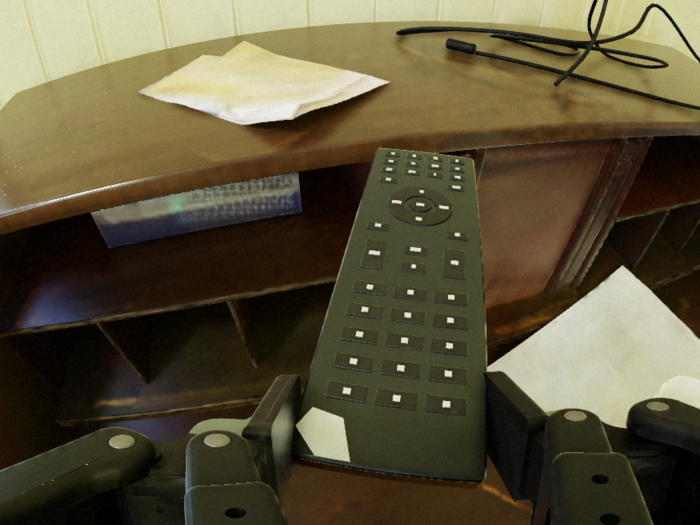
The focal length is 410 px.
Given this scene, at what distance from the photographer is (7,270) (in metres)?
0.305

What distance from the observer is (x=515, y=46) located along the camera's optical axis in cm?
37.0

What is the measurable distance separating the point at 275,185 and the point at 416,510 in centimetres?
30.3

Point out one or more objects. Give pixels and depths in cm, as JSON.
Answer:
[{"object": "black remote control", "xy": [388, 330], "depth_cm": 12.3}, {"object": "black cable", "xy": [455, 46], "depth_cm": 33.5}, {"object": "crumpled beige paper", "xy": [284, 90], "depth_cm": 26.6}]

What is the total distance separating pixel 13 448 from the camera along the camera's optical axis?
252 mm

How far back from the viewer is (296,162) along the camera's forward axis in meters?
0.231

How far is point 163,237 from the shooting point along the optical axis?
13.57 inches

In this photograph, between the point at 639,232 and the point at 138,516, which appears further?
the point at 639,232

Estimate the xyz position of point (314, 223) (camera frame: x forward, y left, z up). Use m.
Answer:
(0.354, 0.031, 0.033)

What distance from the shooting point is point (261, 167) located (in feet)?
0.746

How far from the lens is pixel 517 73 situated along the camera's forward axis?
31.5 cm

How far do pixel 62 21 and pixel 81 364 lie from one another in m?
0.393

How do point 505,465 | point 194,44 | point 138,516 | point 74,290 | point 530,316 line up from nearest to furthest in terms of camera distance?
point 138,516, point 505,465, point 74,290, point 194,44, point 530,316

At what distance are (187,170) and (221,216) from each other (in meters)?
0.131

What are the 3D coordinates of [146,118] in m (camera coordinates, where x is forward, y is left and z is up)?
(0.262, 0.148, 0.103)

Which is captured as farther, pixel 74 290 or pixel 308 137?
pixel 74 290

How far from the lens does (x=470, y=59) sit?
1.089 feet

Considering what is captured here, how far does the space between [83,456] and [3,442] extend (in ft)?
1.099
